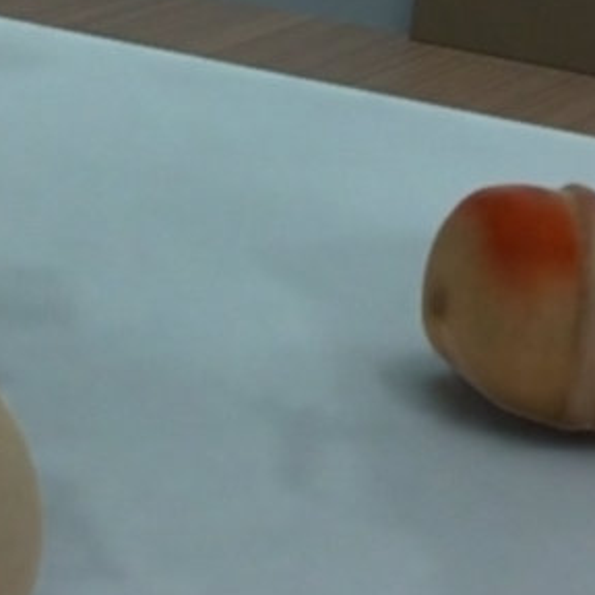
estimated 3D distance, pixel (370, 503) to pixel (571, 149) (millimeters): 327
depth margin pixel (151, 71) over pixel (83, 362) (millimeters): 280
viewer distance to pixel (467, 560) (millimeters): 631
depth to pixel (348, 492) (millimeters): 660
